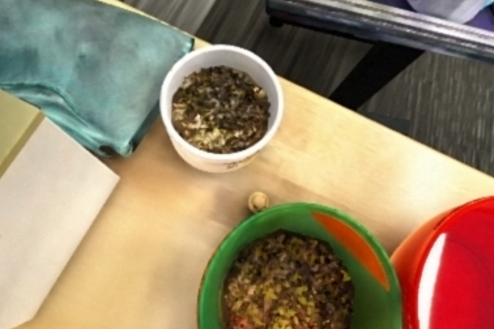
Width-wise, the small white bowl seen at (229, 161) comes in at 8.5 cm.
